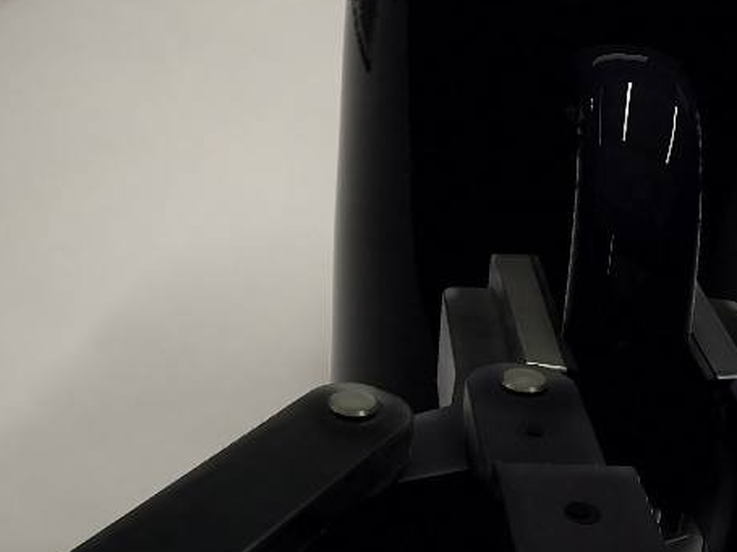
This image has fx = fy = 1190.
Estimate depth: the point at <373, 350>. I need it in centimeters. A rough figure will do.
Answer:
20 cm
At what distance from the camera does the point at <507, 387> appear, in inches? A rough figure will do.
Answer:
5 in
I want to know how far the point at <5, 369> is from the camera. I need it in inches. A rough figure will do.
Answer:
10 in
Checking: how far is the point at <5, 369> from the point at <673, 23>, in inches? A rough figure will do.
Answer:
6 in
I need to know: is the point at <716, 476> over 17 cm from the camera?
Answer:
no
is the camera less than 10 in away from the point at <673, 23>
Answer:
yes
